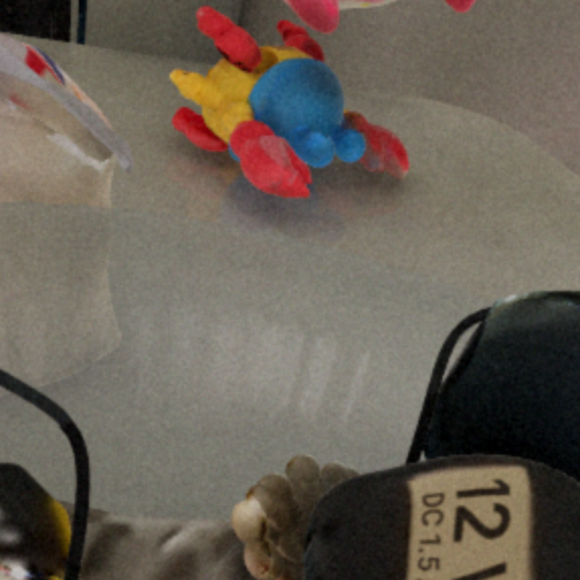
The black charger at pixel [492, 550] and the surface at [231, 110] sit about 15.6 in from each other.
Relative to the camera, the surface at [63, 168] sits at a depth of 11.8 in.
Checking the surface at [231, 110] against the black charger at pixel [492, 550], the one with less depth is the black charger at pixel [492, 550].
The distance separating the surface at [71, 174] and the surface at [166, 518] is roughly 4.9 in.
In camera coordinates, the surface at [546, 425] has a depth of 10.1 in.
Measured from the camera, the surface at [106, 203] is 13.2 in away.
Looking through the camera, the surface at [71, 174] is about 12.0 in away.
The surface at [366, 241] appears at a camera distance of 21.3 in.
